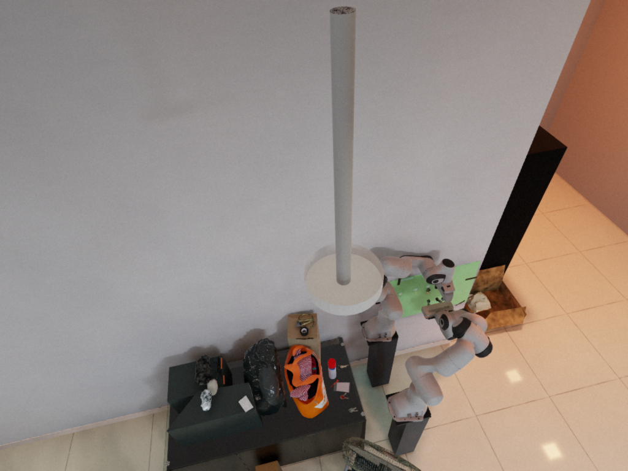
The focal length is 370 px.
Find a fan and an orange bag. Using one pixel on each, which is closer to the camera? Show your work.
Fan: pixel (389, 466), depth ~ 190.0 cm
Orange bag: pixel (309, 412), depth ~ 222.3 cm
Compare the depths: 190.0 < 222.3
Closer: fan
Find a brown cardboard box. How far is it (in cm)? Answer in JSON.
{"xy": [311, 343], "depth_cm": 226.8}
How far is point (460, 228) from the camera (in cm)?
213.3
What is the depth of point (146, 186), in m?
1.506
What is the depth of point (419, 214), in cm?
197.8
